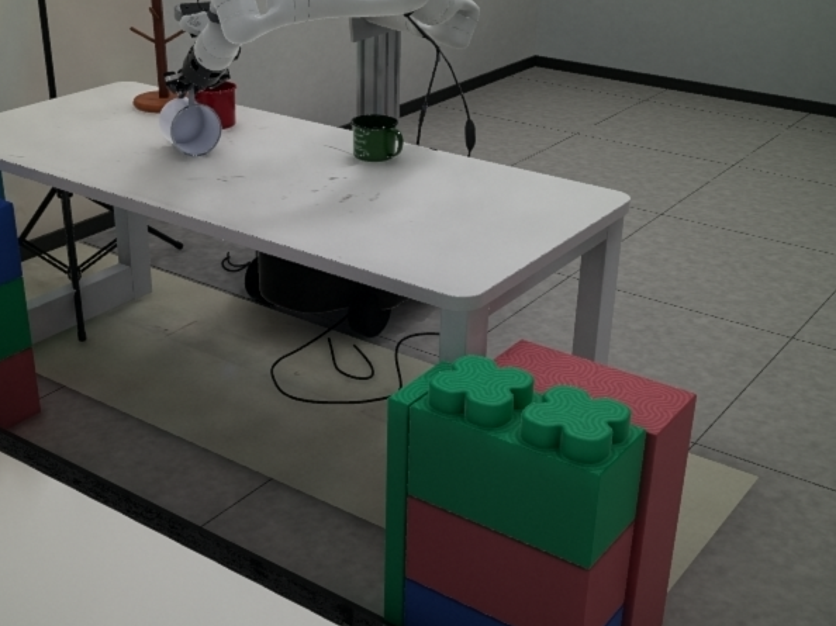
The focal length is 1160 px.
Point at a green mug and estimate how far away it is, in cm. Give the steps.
Position in the image: (382, 131)
Edges: (353, 139), (402, 135)
Span in pixels = sqrt((402 - 353)^2 + (139 - 135)^2) = 49 px
True span ≈ 10.3 cm
Depth = focal length * true span / span in pixels = 1160 * 10.3 / 49 = 243.8 cm
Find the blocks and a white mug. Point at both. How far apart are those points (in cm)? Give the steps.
Blocks: at (510, 529), depth ≈ 164.1 cm
White mug: at (199, 128), depth ≈ 244.3 cm
Difference in the image plane ≈ 89.6 cm
Depth difference = 244.3 - 164.1 = 80.2 cm
Distance = sqrt(difference in the image plane^2 + depth difference^2) = sqrt(89.6^2 + 80.2^2) = 120.3 cm
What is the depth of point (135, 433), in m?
2.477
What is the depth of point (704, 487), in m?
2.312
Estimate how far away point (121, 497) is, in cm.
219.5
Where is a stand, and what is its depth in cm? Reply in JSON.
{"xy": [75, 276], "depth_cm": 291.3}
